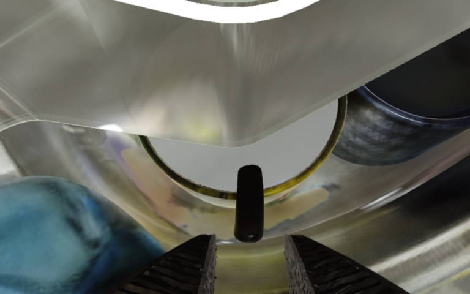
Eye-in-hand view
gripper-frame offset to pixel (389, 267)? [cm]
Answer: 5.4 cm right / 1.8 cm down / 1.0 cm forward.
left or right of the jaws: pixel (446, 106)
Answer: Right.
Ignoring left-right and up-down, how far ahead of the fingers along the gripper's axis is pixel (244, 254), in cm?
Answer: About 6.1 cm.
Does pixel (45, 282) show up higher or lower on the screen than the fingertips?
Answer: Lower.
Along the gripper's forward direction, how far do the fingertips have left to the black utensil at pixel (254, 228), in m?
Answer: About 0.006 m.
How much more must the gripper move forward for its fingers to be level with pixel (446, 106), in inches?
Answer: About 3.0 in.
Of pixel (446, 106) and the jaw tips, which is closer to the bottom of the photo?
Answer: The jaw tips.
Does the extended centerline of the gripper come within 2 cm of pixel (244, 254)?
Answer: No.
